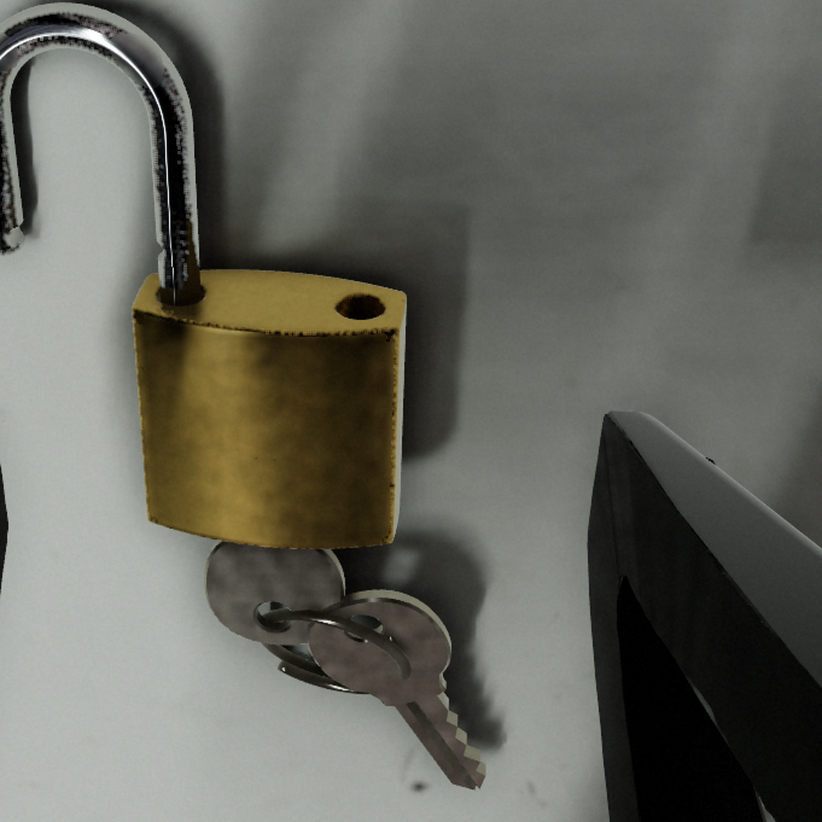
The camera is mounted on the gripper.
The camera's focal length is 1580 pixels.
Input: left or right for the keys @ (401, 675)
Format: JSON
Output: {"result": "right"}
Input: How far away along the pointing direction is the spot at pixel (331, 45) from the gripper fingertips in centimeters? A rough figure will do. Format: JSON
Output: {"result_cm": 3}
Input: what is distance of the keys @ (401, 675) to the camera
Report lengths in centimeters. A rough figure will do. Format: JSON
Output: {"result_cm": 17}
